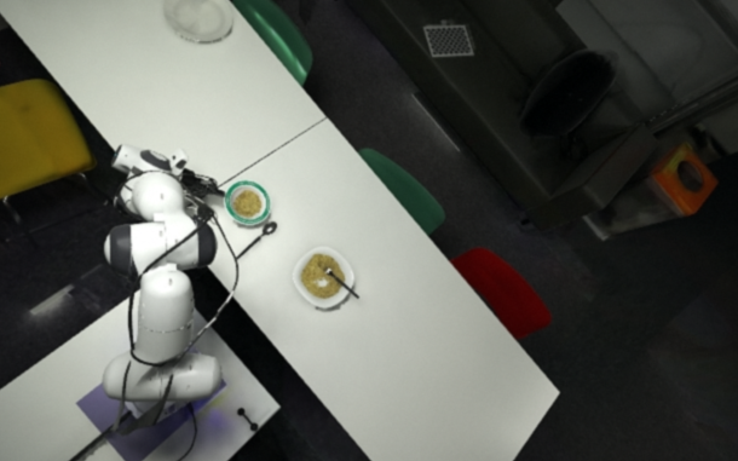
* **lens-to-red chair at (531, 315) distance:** 6.3 ft.
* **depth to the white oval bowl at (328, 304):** 5.1 ft.
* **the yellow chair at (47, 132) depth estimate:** 5.7 ft.
